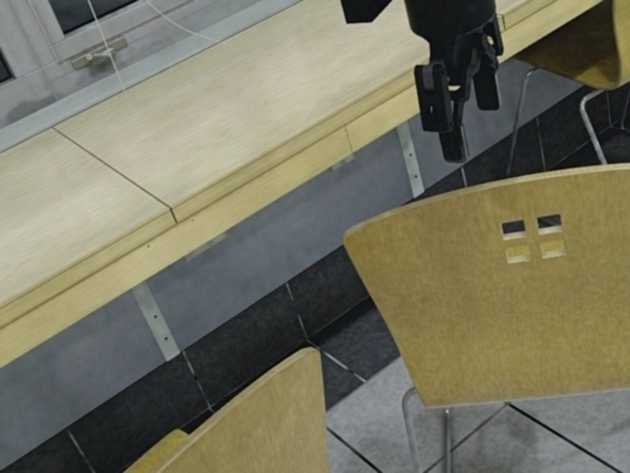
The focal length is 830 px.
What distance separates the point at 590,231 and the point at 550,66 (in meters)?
1.18

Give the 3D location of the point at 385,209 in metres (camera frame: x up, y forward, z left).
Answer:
(0.069, 2.127, -0.183)

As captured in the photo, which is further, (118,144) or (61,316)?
(118,144)

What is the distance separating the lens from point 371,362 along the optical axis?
6.447 feet

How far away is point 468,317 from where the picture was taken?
102.7 centimetres

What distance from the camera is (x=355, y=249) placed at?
961 mm

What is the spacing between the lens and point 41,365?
5.600 feet

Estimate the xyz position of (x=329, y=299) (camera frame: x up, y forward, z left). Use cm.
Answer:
(-16.0, 210.4, -3.7)

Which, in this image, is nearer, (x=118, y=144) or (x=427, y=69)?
(x=427, y=69)

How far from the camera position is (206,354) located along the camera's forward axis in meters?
1.94

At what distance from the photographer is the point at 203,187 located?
1299 millimetres

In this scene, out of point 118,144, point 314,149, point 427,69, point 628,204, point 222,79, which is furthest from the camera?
point 222,79

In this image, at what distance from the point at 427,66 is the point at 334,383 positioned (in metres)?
1.35

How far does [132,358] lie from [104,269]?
63.0 cm

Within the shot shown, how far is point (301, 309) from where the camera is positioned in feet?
6.76

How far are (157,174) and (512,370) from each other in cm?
66.9

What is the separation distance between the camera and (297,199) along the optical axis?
1.95 metres
